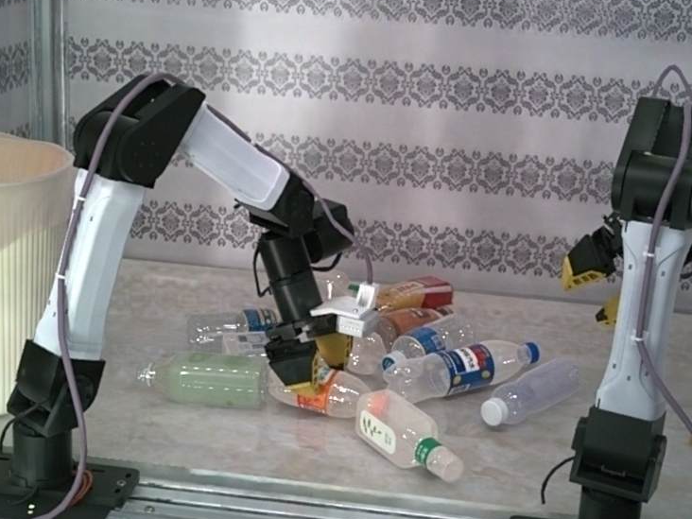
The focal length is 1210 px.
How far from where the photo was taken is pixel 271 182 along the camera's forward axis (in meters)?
1.42

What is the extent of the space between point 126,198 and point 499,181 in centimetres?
84.8

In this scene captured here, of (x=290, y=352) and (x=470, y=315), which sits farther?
(x=470, y=315)

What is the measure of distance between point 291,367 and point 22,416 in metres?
0.34

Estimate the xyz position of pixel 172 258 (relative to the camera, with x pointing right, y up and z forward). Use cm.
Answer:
(-29.9, 0.2, 208.6)

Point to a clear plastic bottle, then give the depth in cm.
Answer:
(562,377), 157.8 cm

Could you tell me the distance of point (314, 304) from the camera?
4.917 feet

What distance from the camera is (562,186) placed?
195.3 cm

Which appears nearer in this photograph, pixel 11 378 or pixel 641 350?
pixel 641 350

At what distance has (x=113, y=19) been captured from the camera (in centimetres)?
197.6

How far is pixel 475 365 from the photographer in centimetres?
159.8

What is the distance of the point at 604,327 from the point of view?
6.174ft

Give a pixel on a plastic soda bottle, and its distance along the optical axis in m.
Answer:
(428,383), 1.558 m

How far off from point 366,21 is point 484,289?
1.589 ft

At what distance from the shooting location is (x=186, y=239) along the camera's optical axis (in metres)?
2.07

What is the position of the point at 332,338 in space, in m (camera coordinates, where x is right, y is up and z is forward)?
(-0.018, -0.102, 1.563)

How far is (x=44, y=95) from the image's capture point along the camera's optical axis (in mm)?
2005

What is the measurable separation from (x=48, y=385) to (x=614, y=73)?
41.24 inches
